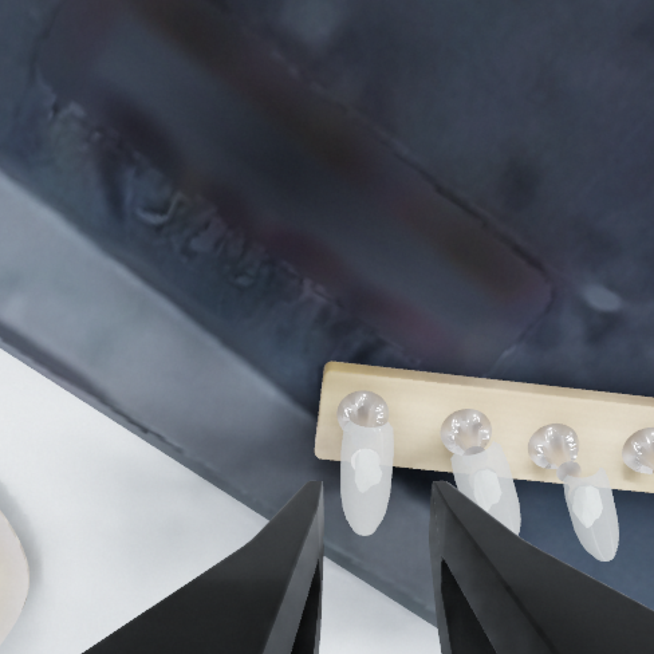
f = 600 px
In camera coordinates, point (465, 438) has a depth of 137 mm.
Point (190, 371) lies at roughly 150 mm from the camera.
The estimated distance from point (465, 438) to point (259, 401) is 52 mm.
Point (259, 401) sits 153 mm from the camera.
